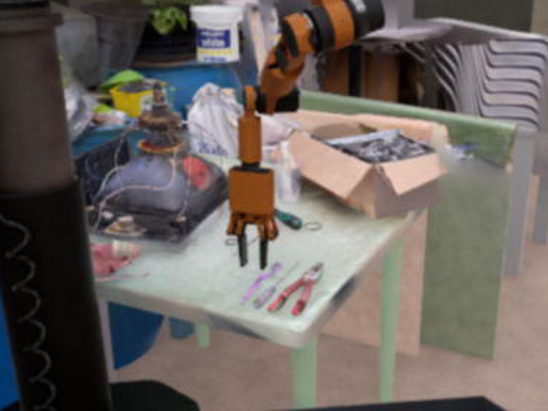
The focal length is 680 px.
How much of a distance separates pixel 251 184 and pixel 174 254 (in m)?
0.341

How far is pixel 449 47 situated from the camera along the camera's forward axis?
270.7cm

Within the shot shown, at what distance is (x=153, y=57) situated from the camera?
8.232 ft

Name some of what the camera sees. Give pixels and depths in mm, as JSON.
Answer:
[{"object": "cardboard box", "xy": [417, 179], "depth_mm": 1629}, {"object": "white paint bucket", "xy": [225, 53], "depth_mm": 2486}]

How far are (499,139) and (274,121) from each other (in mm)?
705

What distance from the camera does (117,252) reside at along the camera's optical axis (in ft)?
4.873

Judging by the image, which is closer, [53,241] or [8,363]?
[53,241]

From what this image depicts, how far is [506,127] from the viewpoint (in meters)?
2.020

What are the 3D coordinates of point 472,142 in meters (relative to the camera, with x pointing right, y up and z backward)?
(0.619, 0.197, -2.074)

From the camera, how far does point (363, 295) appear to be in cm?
236.6

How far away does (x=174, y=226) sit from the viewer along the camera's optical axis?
1574 millimetres

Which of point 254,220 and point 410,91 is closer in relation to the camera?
point 254,220

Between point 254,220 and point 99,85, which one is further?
point 99,85

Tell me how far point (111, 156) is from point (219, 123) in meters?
0.495

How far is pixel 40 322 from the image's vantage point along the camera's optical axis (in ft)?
3.623

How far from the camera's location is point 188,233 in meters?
1.549

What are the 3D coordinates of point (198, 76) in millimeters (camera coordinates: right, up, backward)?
(-275, 475, -2502)

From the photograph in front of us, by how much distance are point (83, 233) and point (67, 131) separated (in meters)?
0.172
